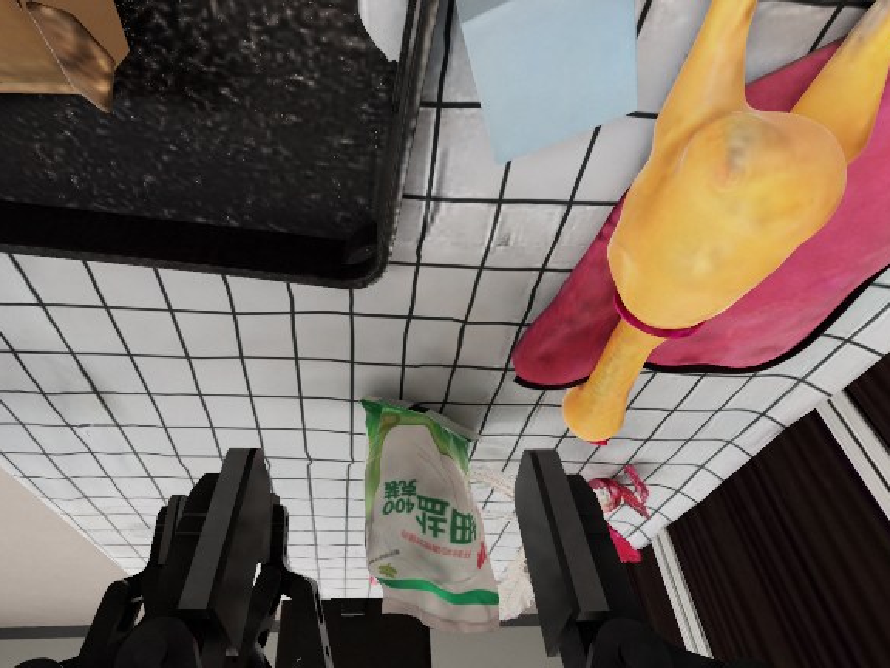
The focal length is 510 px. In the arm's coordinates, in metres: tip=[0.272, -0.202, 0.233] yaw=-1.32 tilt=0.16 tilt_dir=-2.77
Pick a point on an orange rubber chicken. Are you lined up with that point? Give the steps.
Orange rubber chicken: pixel (711, 221)
Where the gripper would land: (384, 137)
Gap right in the image ~ 0.127 m
Gap up in the image ~ -0.006 m
Image right, in the arm's axes = (cos(yaw), sin(yaw)) = (cos(-1.32), sin(-1.32)) = (0.248, -0.969)
Image up, in the arm's axes = (-sin(yaw), cos(yaw)) = (0.969, 0.248)
Move = gap right * image right + gap up * image up = 0.127 * (0.248, -0.969) + (-0.006) * (0.969, 0.248) = (0.026, -0.125) m
Goal = tip + move = (0.272, -0.202) + (0.026, -0.125) = (0.298, -0.327) m
Length of the move = sqrt(0.026**2 + (-0.125)**2) = 0.128 m
Lined up (within 0.02 m)? 0.128 >= 0.02, so no
